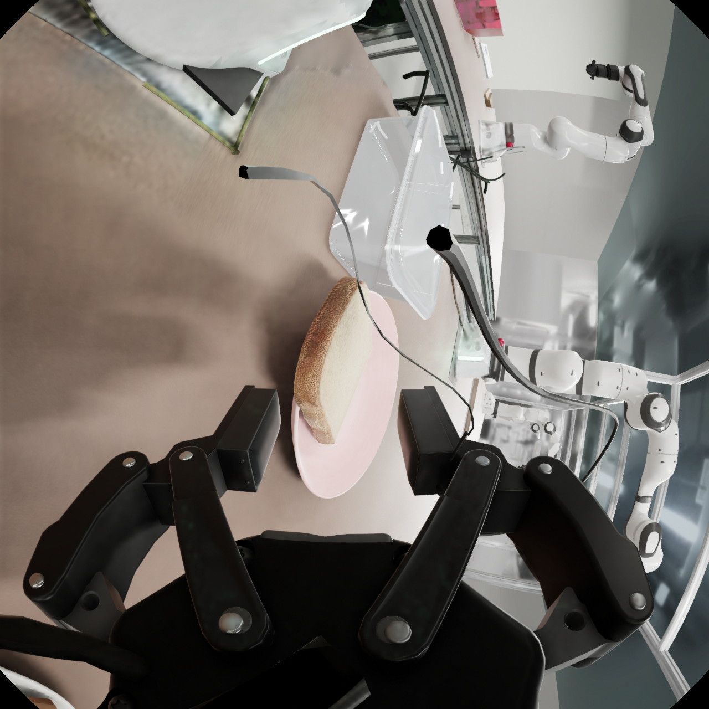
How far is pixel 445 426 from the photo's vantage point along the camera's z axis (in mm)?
111

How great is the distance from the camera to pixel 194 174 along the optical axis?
14.4cm

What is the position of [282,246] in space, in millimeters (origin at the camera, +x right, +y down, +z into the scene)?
(-51, -77, 222)

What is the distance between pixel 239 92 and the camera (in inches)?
5.69

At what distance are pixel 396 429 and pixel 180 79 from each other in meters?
0.520

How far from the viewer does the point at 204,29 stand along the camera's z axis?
0.087 meters

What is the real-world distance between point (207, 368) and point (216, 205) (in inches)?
3.78

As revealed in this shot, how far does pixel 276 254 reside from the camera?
218mm

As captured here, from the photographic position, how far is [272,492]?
0.252 meters

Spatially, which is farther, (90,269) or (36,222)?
(90,269)

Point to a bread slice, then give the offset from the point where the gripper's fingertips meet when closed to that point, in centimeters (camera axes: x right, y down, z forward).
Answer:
[332, 352], offset (-0.7, -2.2, 5.5)

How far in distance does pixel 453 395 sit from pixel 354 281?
2.985 ft

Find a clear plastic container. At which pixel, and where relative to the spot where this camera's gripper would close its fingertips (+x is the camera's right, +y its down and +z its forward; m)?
(423, 215), offset (0.071, -0.151, 0.131)

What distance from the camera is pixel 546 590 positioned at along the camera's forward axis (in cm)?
6.1

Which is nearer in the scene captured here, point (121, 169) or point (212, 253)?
point (121, 169)

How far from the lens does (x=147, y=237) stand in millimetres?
131

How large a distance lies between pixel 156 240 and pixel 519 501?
18.5 cm

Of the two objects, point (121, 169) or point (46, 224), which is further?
point (121, 169)

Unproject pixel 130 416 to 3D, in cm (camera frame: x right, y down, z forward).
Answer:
(-11.3, 3.1, 13.6)
